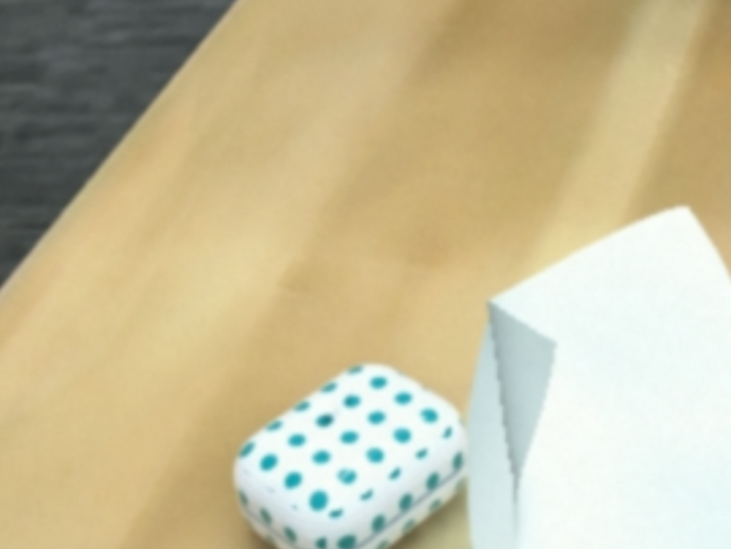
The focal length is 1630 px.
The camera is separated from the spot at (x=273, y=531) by 0.441 m.
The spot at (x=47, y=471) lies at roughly 0.493 m from the camera.
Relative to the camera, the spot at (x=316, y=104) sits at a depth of 0.641 m.
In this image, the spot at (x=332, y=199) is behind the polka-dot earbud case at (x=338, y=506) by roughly 0.161 m.
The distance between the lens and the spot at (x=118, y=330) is 0.543 m.
